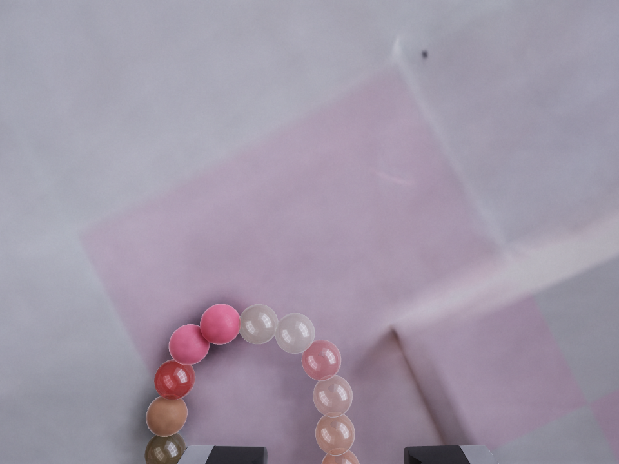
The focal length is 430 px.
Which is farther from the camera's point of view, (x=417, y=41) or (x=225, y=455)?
(x=417, y=41)

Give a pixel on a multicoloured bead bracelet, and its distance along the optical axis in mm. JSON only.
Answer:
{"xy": [169, 373], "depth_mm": 109}

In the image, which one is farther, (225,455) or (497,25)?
(497,25)

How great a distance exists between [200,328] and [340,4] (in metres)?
0.09

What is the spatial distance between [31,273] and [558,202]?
0.474 feet

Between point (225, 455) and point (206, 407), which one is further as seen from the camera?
point (206, 407)

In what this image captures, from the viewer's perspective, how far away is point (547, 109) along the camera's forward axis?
4.45 inches

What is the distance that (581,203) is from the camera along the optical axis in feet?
0.37

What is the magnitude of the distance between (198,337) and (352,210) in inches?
2.05

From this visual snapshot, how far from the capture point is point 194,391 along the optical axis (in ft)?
0.39

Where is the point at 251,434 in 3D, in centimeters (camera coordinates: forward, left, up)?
(11.8, 1.6, -5.6)

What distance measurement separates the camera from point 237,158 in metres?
0.12

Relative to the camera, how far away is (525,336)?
0.11 m

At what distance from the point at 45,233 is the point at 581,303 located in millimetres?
146

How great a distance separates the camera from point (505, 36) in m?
0.11

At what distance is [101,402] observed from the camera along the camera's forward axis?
0.12 metres

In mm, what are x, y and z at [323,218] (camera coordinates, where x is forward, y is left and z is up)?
(116, -4, 4)

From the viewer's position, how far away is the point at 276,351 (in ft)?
0.39
